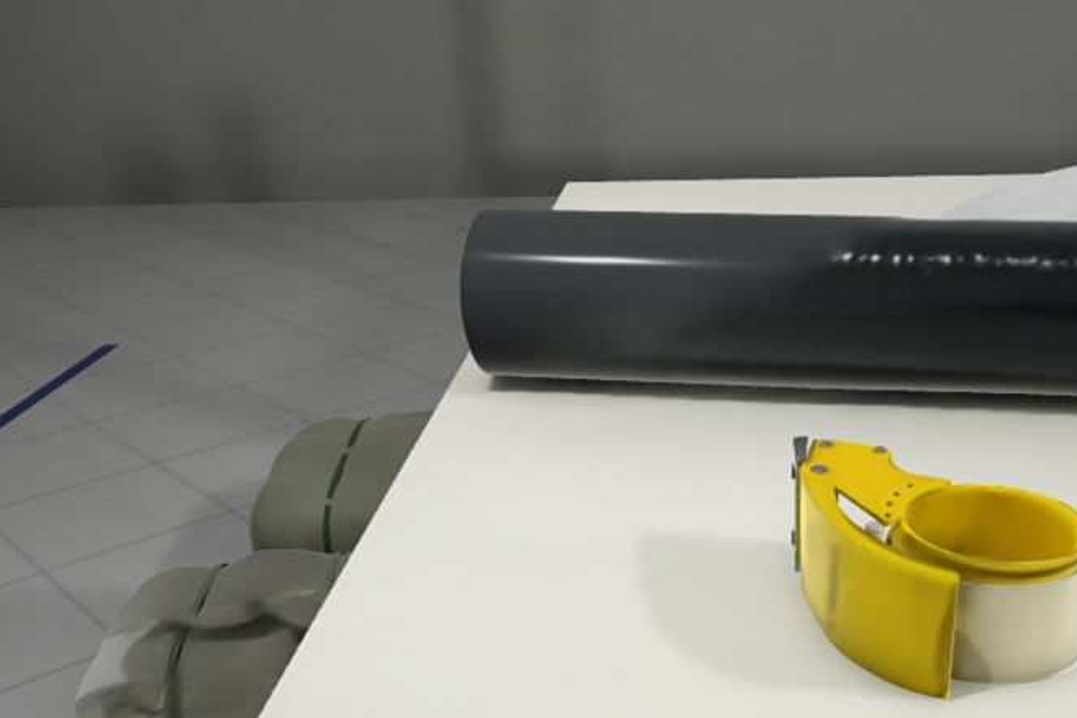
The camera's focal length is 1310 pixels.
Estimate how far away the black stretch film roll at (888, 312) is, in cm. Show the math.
Real size ≈ 10.5 cm
Edge pixels: (886, 389), (892, 216)
Size in the image = √((892 - 886)² + (389 - 216)²) = 173 px
Distance from the camera = focal length · real size / size in the image = 1310 · 10.5 / 173 = 79.5 cm
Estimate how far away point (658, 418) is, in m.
0.80
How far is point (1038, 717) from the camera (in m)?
0.50
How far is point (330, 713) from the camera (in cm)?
51.0
